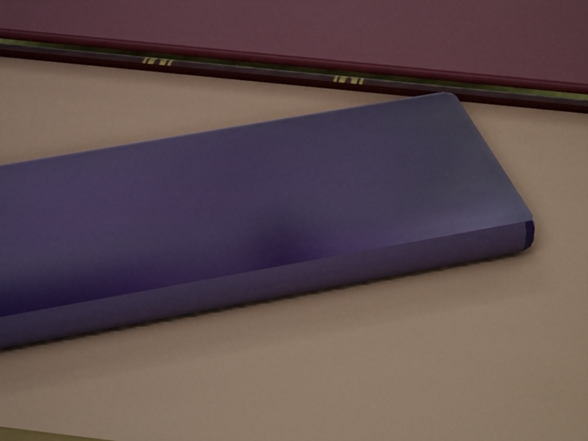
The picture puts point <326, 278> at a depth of 0.47 m.
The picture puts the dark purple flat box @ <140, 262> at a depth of 0.47 m.
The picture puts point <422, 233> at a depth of 0.48 m.
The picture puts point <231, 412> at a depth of 0.44 m.
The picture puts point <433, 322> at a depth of 0.47 m.
